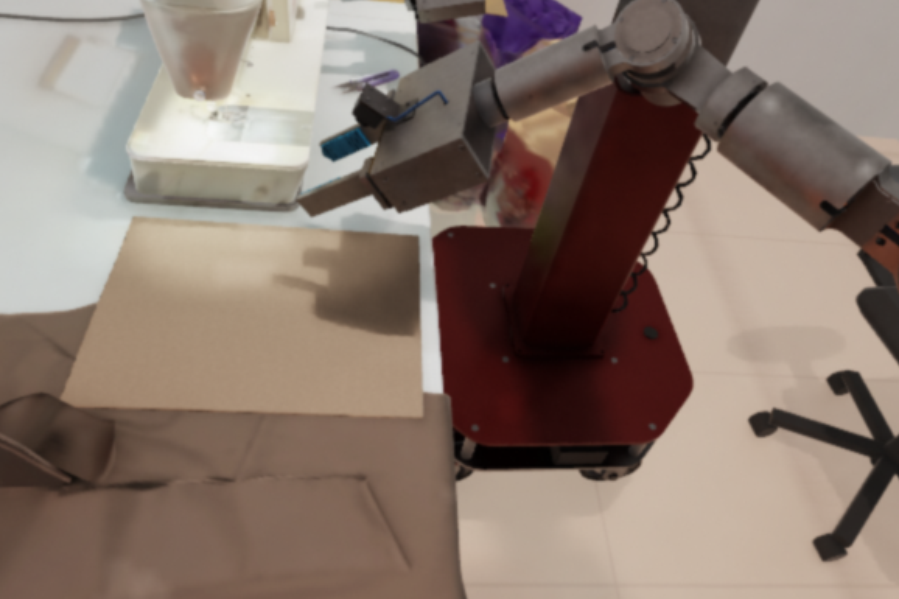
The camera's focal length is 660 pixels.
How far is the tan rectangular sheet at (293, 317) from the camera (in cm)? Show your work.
Physical size ≈ 30.0 cm
Endpoints: (93, 311), (421, 322)
Size in the image = √((421 - 93)² + (322 - 311)²) = 328 px
Distance = focal length × physical size / size in the image = 660 × 30.0 / 328 = 60.4 cm
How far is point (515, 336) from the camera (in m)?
1.21
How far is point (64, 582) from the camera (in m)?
0.45
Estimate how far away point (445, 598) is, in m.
0.48
